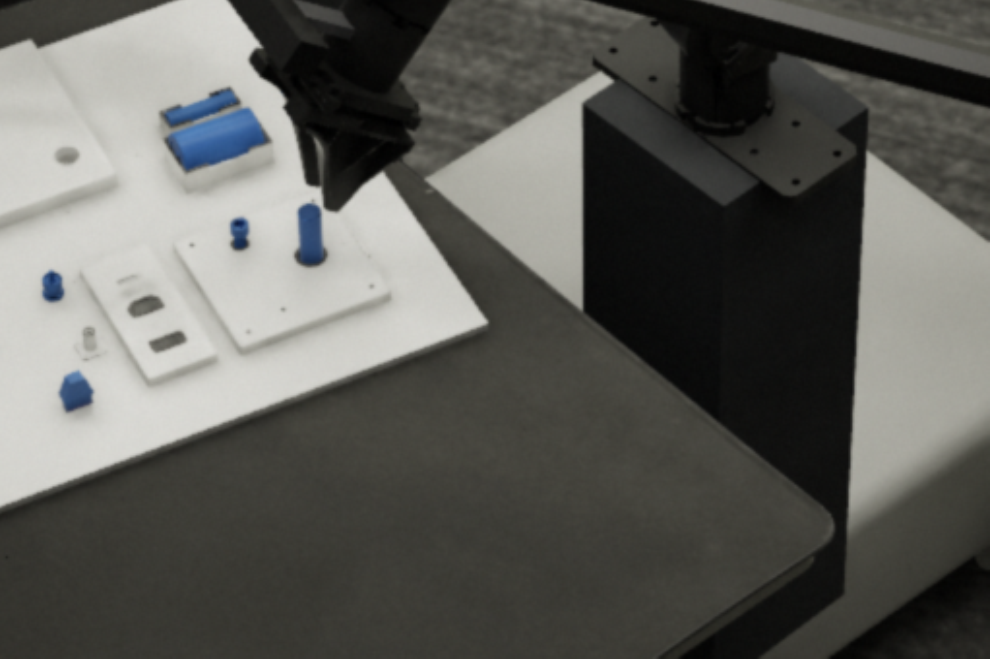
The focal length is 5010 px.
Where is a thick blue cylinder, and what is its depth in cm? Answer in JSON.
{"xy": [192, 140], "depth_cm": 339.9}
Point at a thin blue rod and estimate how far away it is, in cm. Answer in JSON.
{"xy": [221, 101], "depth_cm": 345.1}
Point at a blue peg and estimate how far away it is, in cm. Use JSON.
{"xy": [312, 218], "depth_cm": 332.0}
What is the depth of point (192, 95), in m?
3.48
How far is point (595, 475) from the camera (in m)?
3.23
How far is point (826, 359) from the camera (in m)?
3.61
